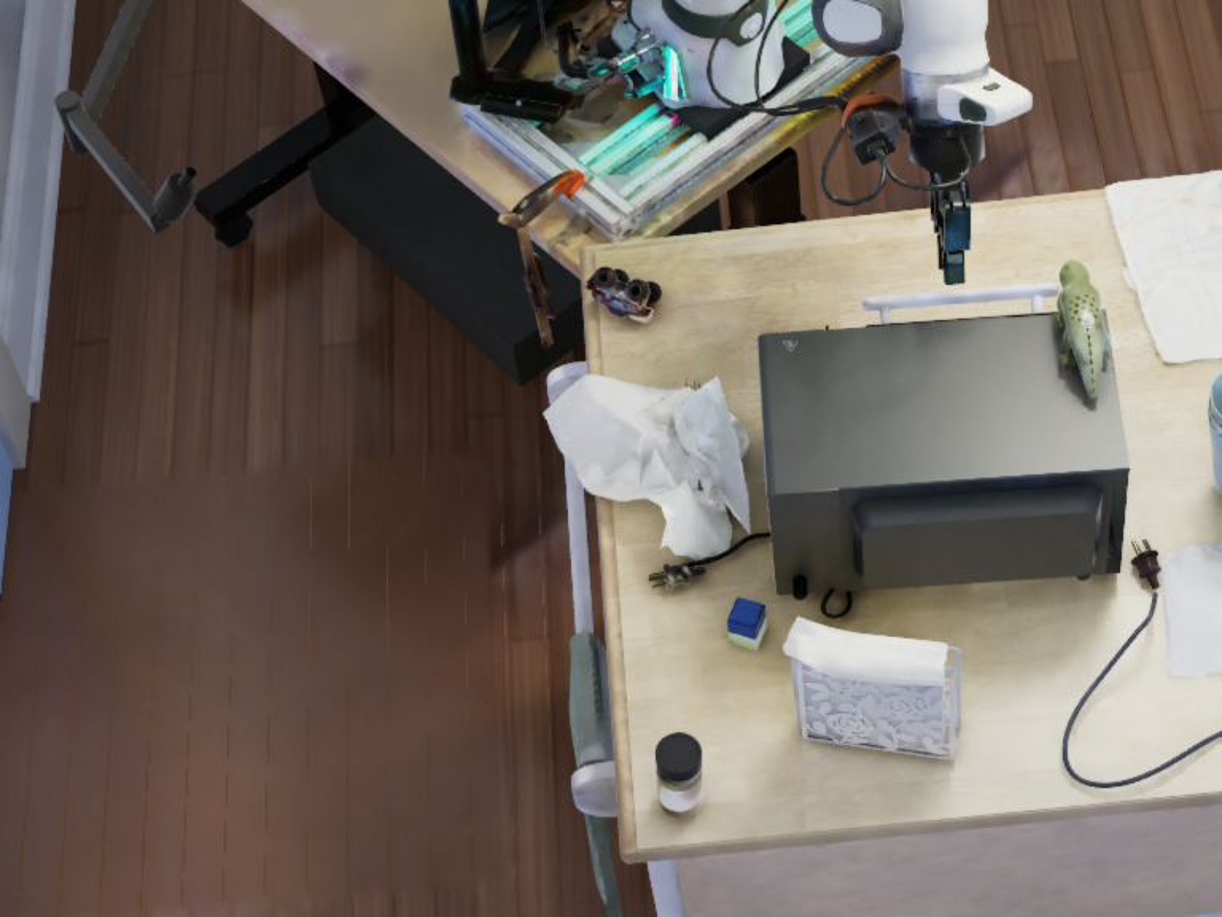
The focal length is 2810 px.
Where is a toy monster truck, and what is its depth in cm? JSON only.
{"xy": [616, 282], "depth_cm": 319.6}
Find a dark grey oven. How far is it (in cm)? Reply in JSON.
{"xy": [953, 424], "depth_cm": 282.5}
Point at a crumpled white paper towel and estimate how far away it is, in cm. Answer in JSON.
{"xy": [691, 429], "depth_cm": 302.4}
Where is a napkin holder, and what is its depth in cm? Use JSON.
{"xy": [901, 714], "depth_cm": 277.9}
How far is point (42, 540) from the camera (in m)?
4.226
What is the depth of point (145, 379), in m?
4.389
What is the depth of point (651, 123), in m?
3.398
